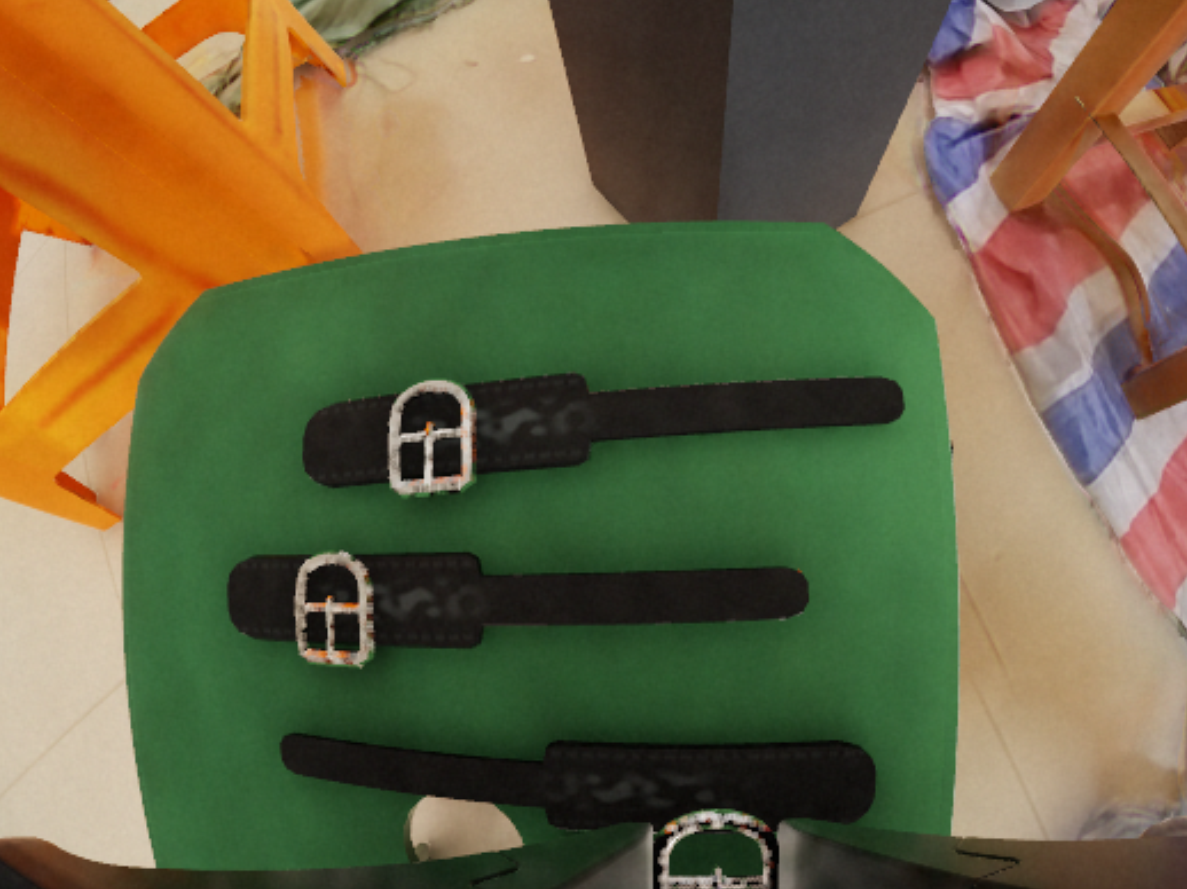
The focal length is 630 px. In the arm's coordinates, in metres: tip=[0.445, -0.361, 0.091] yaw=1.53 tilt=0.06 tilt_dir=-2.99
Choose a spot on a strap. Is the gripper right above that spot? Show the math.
Strap: at (532, 431)
Spot straight below the gripper: (712, 782)
Gap right in the image ≈ -0.035 m
Gap up in the image ≈ 0.067 m
Image right, in the arm's axes = (cos(yaw), sin(yaw)) = (cos(1.53), sin(1.53)) = (0.041, 0.999)
Image up, in the arm's axes = (-sin(yaw), cos(yaw)) = (-0.999, 0.041)
Move = gap right * image right + gap up * image up = -0.035 * (0.041, 0.999) + 0.067 * (-0.999, 0.041) = (-0.068, -0.032) m
Target = tip + move = (0.445, -0.361) + (-0.068, -0.032) = (0.377, -0.393) m
Length of the move = sqrt((-0.068)^2 + (-0.032)^2) = 0.075 m
Lined up (within 0.02 m)? 0.075 >= 0.02, so no
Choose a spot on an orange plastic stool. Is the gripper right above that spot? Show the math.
Orange plastic stool: at (72, 154)
Spot straight below the gripper: (712, 782)
Gap right in the image ≈ -0.266 m
Gap up in the image ≈ 0.208 m
Image right, in the arm's axes = (cos(yaw), sin(yaw)) = (cos(1.53), sin(1.53)) = (0.041, 0.999)
Image up, in the arm's axes = (-sin(yaw), cos(yaw)) = (-0.999, 0.041)
Move = gap right * image right + gap up * image up = -0.266 * (0.041, 0.999) + 0.208 * (-0.999, 0.041) = (-0.219, -0.257) m
Target = tip + move = (0.445, -0.361) + (-0.219, -0.257) = (0.226, -0.618) m
Length of the move = sqrt((-0.219)^2 + (-0.257)^2) = 0.338 m
Lined up (within 0.02 m)? 0.338 >= 0.02, so no
